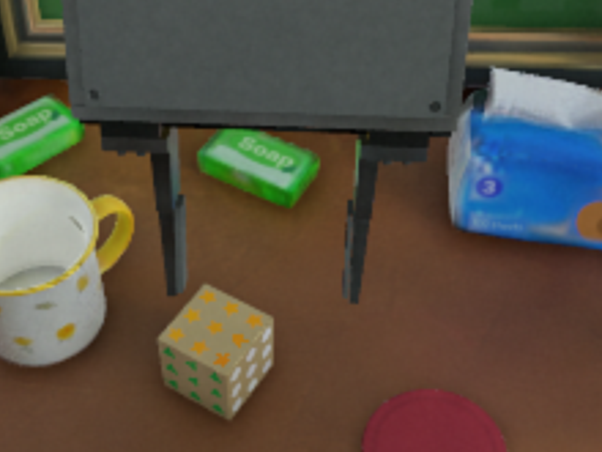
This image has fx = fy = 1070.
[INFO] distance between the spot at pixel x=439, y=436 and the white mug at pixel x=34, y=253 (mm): 305
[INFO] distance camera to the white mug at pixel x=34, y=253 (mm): 741
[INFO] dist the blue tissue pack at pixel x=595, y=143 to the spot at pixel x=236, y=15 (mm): 412
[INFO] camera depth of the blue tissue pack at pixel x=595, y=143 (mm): 741
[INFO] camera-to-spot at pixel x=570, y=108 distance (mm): 733
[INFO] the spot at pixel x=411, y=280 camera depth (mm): 757
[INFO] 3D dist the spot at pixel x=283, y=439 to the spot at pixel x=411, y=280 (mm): 158
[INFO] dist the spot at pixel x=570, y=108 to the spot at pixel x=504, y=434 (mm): 226
